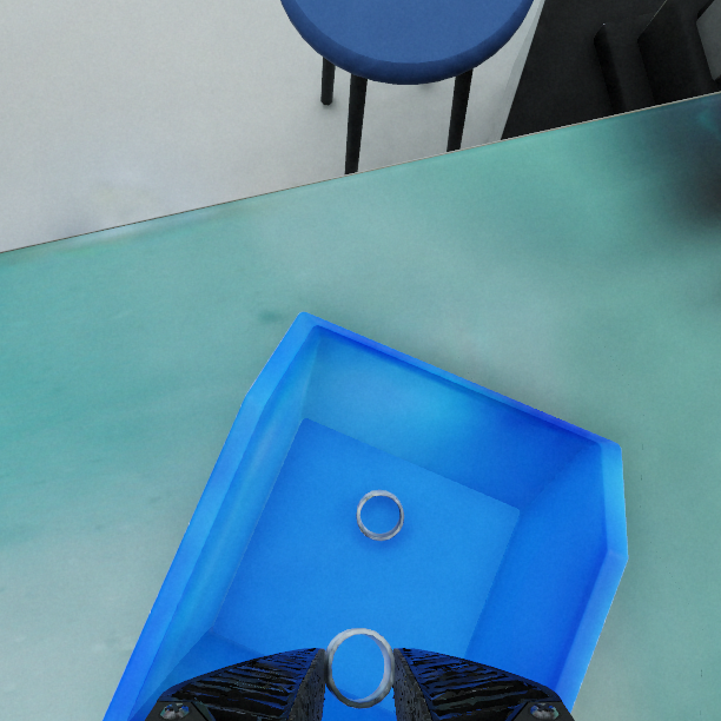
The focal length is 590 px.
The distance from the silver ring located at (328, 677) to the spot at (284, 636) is 0.084 meters.
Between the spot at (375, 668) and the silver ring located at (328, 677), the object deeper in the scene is the spot at (375, 668).
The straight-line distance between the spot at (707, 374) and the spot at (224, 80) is 1.008 meters.
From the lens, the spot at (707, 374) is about 0.234 meters away.
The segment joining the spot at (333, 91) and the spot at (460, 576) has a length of 0.977 meters.
